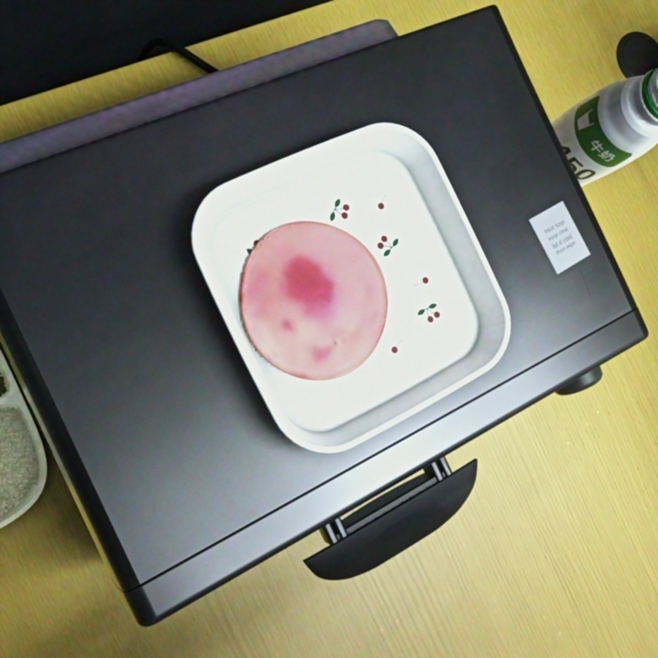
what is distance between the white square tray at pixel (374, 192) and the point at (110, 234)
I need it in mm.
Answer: approximately 144 millimetres
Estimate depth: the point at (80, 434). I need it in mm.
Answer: approximately 358 millimetres
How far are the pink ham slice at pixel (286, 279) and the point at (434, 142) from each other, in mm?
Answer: approximately 125 millimetres
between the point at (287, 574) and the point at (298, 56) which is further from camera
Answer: the point at (287, 574)
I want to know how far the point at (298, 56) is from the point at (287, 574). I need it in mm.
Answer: approximately 374 millimetres
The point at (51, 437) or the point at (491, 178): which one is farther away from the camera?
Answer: the point at (491, 178)
